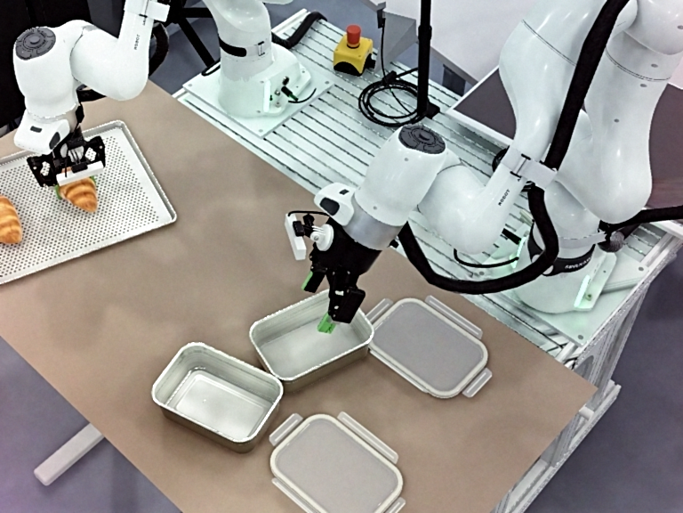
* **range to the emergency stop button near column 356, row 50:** 2.3 meters.
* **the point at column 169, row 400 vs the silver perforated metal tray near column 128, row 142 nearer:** The point at column 169, row 400.
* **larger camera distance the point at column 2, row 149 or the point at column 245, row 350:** The point at column 2, row 149.
